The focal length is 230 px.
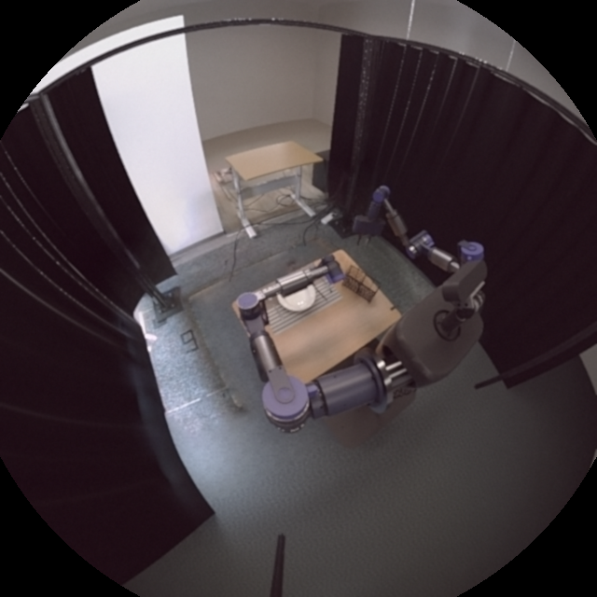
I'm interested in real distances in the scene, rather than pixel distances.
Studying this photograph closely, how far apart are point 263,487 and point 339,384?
4.582ft

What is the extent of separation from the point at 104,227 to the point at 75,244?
396 millimetres

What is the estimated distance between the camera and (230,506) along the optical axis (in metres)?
1.14

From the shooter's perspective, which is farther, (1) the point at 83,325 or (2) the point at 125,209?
(2) the point at 125,209

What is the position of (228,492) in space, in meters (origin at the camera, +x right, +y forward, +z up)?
(-0.501, 1.196, -1.385)

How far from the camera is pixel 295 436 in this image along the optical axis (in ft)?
4.77

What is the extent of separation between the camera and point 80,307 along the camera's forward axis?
0.99 m

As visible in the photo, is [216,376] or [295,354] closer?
[295,354]

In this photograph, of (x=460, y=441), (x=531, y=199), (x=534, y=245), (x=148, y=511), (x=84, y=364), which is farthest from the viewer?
(x=460, y=441)

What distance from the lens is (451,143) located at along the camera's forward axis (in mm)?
1237

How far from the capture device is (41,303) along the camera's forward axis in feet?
2.03

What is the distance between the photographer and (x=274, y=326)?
4.000 feet

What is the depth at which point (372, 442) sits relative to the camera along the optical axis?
1.42 meters

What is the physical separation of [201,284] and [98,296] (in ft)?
3.27

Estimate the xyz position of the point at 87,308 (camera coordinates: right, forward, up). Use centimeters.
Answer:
(-139.2, 108.6, -6.5)

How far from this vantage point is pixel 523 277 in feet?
4.04

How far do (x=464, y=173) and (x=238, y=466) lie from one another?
2758 mm

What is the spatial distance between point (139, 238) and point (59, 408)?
145.0cm

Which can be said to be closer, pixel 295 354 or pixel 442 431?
pixel 295 354

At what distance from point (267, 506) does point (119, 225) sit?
233.3 centimetres

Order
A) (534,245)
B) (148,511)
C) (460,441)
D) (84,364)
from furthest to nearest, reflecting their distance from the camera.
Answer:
(460,441) > (534,245) > (84,364) > (148,511)

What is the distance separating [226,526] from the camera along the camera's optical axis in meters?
1.04

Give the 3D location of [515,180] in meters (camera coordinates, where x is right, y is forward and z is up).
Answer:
(1.516, 0.966, 0.825)
